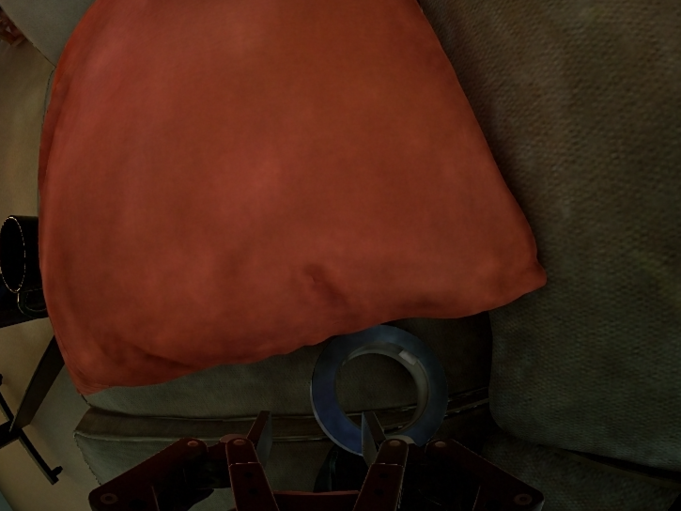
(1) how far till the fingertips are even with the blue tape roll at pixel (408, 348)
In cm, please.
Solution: 7.7cm
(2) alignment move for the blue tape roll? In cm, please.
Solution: Right: 7.3cm, up: 2.7cm
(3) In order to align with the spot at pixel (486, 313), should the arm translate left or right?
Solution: Right
